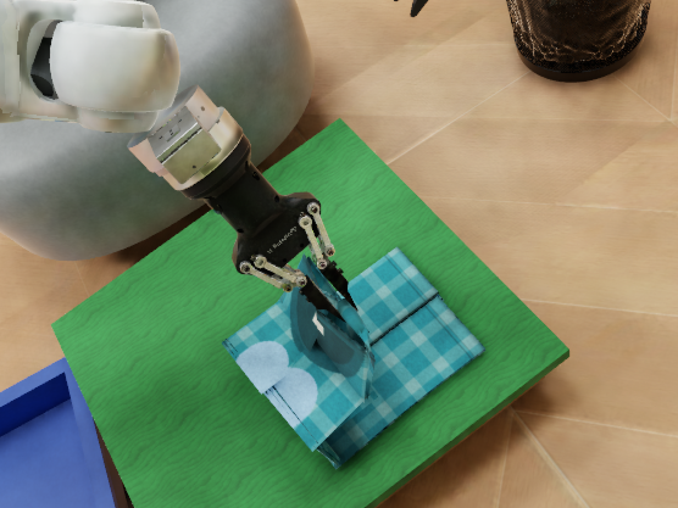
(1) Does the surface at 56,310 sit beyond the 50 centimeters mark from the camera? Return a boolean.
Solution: true
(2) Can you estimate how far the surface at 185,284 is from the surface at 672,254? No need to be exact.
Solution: ~60 centimeters
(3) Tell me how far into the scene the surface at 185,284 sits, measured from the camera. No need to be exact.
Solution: ~95 centimeters
